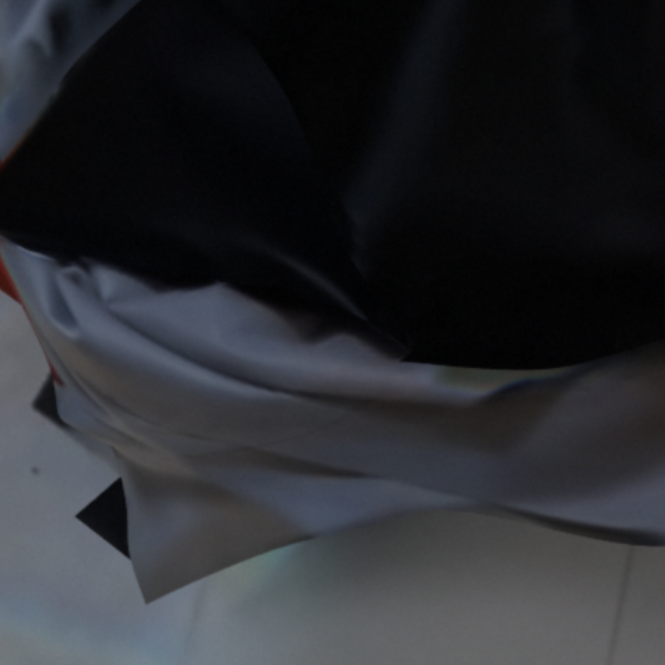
Prompt: Based on this photo, what's the distance between the spot at (124, 207) and the spot at (343, 454)? [centimeters]
Response: approximately 16.4 centimeters

Prompt: For the spot at (343, 454) and the spot at (587, 102), how much farther from the camera is the first? [centimeters]
Response: approximately 14.0 centimeters

Prompt: quick check: the spot at (401, 226) or the spot at (223, 386) closer to cam?
Response: the spot at (401, 226)

Prompt: Distance of the spot at (124, 207) from the lens? [centimeters]
Response: approximately 58.9 centimeters

Prompt: The spot at (209, 447) is how far from the camera? [centimeters]
Response: approximately 64.9 centimeters

Prompt: How far do you reckon the spot at (587, 102) is from the spot at (209, 447)? [centimeters]
Response: approximately 27.8 centimeters

Prompt: Taking depth into account, what's the distance between the spot at (401, 226) and the spot at (475, 213)? [centimeters]
Response: approximately 3.3 centimeters

